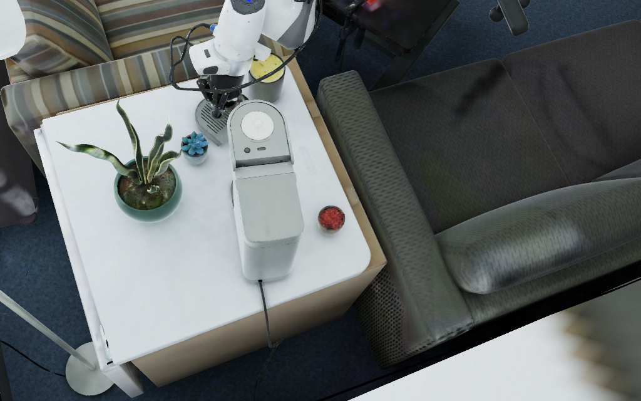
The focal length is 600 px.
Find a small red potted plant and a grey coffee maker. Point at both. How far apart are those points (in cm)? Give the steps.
Small red potted plant: pixel (326, 220), depth ≈ 133.5 cm
Grey coffee maker: pixel (256, 192), depth ≈ 109.5 cm
Offset in the image plane ≈ 14.1 cm
Depth offset = 133.5 - 109.5 = 24.0 cm
Total distance = √(offset in the image plane² + depth offset²) = √(14.1² + 24.0²) = 27.8 cm
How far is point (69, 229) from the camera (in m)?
1.350
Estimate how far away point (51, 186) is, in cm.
138.1
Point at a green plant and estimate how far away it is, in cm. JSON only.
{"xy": [144, 178], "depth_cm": 126.1}
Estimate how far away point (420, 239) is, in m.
1.473
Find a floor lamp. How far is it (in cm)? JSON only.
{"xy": [91, 376], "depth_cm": 182.5}
